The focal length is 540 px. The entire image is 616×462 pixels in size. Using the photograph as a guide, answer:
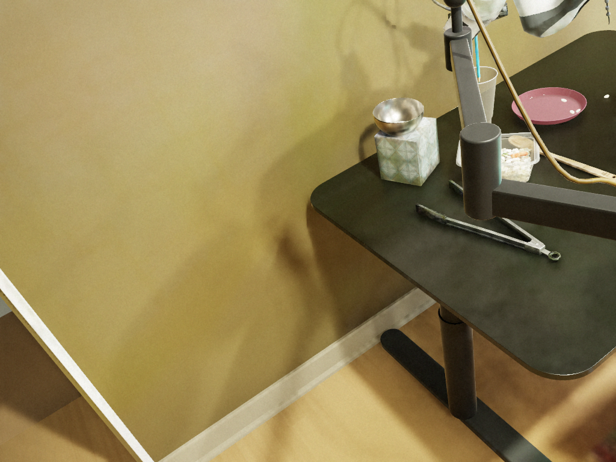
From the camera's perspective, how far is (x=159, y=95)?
113.2 centimetres

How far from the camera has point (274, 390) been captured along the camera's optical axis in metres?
1.727

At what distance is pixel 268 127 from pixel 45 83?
1.617 feet

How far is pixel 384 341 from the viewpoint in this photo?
185.2 centimetres

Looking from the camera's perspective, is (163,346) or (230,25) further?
(163,346)

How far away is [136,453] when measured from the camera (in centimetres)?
154.4

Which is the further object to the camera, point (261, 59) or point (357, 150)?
point (357, 150)

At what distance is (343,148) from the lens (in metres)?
1.458

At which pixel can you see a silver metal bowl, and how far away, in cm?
[399, 105], 136.3 cm

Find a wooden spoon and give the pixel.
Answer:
(601, 172)

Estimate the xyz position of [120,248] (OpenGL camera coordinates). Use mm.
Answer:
(-426, -39, -1237)

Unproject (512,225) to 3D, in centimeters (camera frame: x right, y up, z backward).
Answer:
(42.8, 1.1, -114.1)

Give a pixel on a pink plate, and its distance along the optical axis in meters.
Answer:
(535, 107), 1.506 meters

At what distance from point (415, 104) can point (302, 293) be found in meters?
0.636

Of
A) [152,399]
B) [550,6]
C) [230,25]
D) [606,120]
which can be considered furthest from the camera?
[152,399]

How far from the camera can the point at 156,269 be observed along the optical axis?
1.312m

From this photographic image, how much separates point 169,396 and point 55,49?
3.122ft

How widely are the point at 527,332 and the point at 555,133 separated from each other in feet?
2.175

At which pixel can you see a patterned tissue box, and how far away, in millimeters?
[411,163], 1324 millimeters

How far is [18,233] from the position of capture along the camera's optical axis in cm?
110.2

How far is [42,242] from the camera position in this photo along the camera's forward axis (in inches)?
44.71
